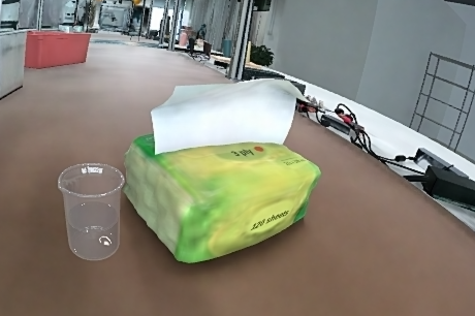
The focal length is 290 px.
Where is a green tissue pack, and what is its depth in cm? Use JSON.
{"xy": [185, 200], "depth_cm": 15.7}
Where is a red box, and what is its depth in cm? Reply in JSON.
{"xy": [74, 43], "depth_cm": 82.1}
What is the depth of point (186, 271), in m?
0.173
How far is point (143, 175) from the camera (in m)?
0.194
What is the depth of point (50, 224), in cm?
18.5
